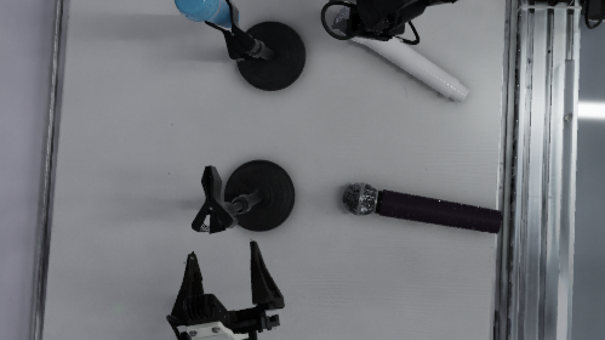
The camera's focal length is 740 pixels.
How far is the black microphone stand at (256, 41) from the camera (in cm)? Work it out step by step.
Actual size ≈ 9.2 cm
Opposite edges: (237, 67), (273, 20)
Size in the image = sqrt((273 - 237)^2 + (67 - 20)^2) = 59 px
Distance from the camera = focal length * actual size / size in the image = 740 * 9.2 / 59 = 115.4 cm
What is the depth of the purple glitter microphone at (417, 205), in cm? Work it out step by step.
Actual size ≈ 23.9 cm
Opposite edges: (343, 196), (501, 217)
Size in the image = sqrt((501 - 343)^2 + (217 - 196)^2) = 159 px
Distance from the camera = focal length * actual size / size in the image = 740 * 23.9 / 159 = 111.2 cm
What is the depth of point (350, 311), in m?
1.150
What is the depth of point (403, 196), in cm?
112.1
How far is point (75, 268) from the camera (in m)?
1.183
